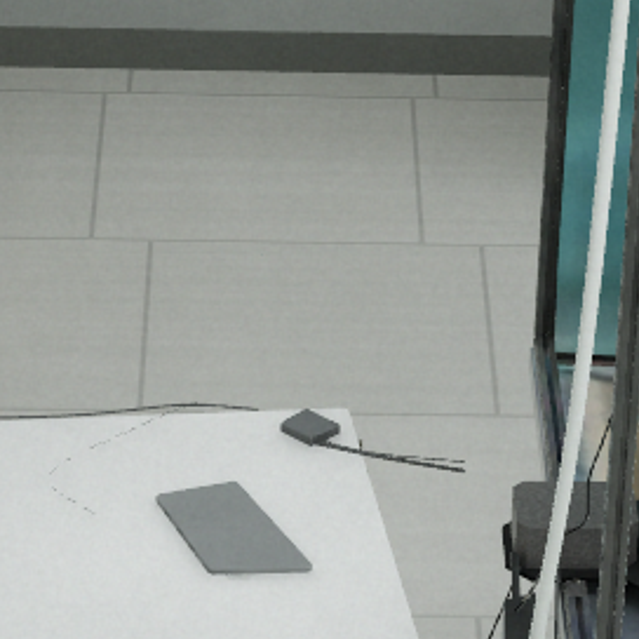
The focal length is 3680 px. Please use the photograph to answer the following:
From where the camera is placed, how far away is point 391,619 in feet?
11.249

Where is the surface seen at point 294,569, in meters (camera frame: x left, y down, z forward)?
(0.023, 0.237, 3.489)

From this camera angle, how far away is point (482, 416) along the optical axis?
514.2 centimetres

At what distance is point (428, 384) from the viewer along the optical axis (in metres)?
5.217

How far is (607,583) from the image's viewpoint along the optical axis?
3078mm

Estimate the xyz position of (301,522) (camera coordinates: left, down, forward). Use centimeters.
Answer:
(1.7, 19.7, 357.0)

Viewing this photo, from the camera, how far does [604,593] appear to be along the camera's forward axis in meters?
3.083

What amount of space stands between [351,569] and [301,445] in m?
0.230

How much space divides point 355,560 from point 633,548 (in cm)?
27.3

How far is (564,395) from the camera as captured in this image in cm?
376.1

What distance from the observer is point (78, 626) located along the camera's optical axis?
340.8cm

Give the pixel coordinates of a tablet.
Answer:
(236,529)

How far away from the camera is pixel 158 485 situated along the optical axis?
3624mm

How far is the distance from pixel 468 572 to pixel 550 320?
1.040 meters
